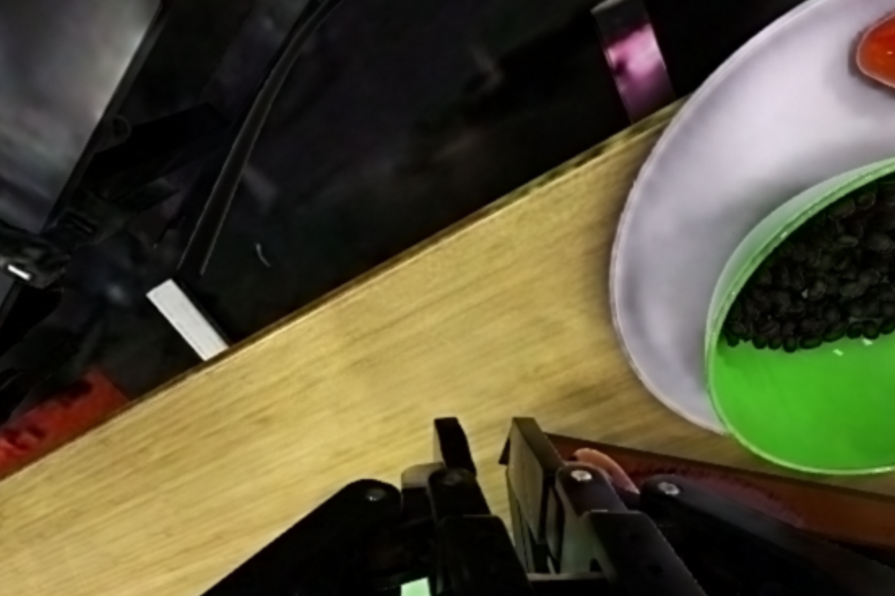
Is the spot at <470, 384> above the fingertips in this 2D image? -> Yes.
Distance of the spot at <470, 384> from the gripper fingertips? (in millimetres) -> It measures 175 millimetres.
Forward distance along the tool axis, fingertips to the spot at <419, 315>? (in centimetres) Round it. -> 16 centimetres in the pointing direction.
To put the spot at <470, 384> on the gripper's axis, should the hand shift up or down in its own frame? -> Go down.
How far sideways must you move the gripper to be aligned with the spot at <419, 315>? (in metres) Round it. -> It comes to 0.01 metres left.
